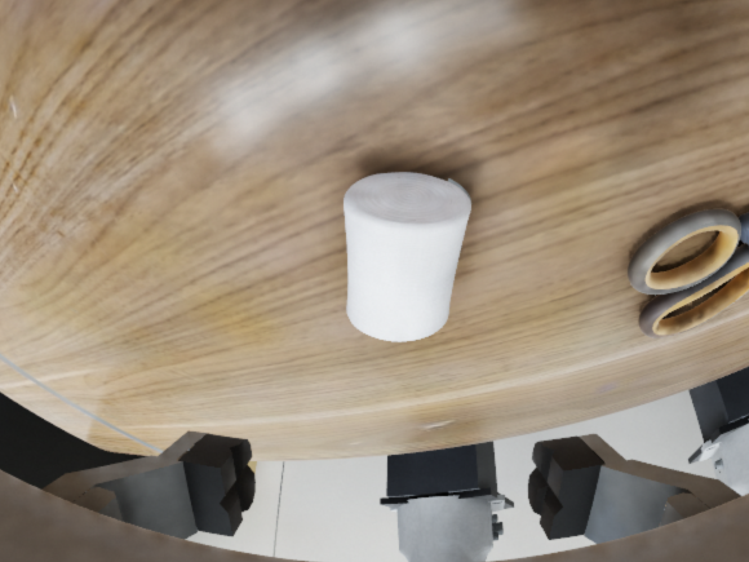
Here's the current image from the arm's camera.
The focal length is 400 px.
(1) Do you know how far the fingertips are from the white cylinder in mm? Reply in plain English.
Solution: 58 millimetres in a straight line.
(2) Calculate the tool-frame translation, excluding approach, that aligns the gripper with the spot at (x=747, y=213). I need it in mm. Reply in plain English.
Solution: 142 millimetres to the right and 67 millimetres up, then it's aligned.
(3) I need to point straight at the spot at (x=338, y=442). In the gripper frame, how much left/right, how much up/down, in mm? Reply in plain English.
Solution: The alignment correction needed for the spot at (x=338, y=442) in the gripper's frame is 45 millimetres to the left and 106 millimetres down.
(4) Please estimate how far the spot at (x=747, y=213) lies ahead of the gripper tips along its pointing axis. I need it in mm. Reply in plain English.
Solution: 35 millimetres forward.
